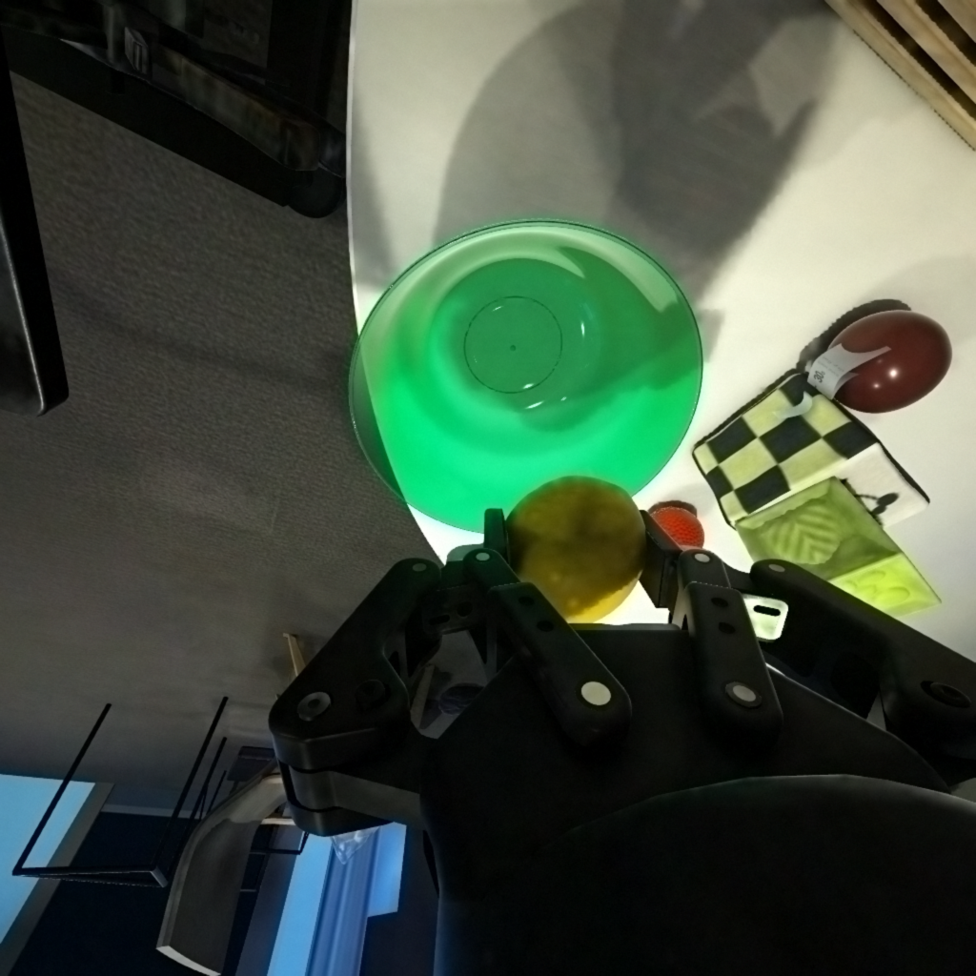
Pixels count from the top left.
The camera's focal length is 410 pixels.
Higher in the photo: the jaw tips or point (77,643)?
The jaw tips
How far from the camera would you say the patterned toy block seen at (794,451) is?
0.229 m
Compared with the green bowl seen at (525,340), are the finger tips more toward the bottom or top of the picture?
Bottom
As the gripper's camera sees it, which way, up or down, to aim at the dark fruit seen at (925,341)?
Up
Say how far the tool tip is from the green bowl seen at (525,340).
0.123 m
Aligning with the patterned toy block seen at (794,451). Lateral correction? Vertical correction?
0.140 m right, 0.014 m up
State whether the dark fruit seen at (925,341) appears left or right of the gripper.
Right
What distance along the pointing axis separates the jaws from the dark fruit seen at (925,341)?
0.060 m
